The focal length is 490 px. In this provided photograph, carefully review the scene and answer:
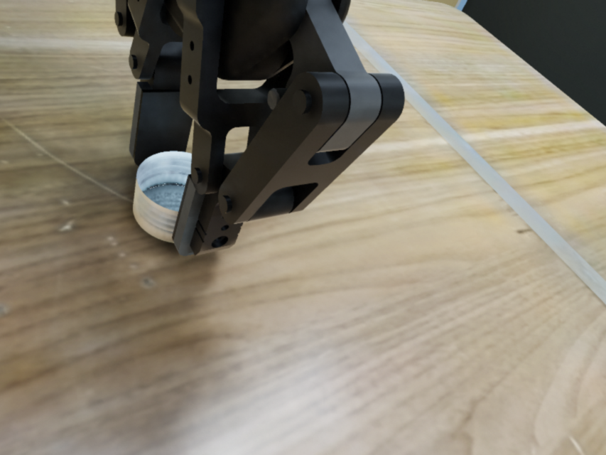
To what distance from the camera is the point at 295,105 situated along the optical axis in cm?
10.4

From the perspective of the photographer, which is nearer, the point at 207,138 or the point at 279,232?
the point at 207,138

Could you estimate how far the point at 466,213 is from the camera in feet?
0.912

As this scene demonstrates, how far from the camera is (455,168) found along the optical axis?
30.9 cm

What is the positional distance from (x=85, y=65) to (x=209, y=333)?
16.7cm

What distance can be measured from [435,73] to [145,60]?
29.1cm

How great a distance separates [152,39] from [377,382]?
144 mm

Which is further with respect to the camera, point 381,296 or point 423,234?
point 423,234

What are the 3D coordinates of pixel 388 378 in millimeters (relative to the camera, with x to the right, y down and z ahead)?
(32, 57, 185)

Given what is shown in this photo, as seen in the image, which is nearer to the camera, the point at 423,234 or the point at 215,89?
the point at 215,89

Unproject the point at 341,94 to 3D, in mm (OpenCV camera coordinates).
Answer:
(8, -27, 101)

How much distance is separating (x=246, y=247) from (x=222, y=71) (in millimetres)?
89

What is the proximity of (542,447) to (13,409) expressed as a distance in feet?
0.597

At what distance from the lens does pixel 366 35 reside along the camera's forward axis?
0.410 meters

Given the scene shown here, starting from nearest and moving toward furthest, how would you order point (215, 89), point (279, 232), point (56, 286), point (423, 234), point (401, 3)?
point (215, 89)
point (56, 286)
point (279, 232)
point (423, 234)
point (401, 3)

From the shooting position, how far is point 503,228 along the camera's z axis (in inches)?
11.01

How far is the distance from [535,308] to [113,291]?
0.638ft

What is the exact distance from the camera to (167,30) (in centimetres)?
16.4

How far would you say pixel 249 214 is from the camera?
0.137 meters

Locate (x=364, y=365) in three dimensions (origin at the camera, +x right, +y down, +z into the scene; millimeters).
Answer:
(24, 53, 186)

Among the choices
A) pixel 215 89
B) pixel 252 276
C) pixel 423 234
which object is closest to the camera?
pixel 215 89

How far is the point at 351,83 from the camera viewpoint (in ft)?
0.340

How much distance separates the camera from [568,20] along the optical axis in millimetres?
1506
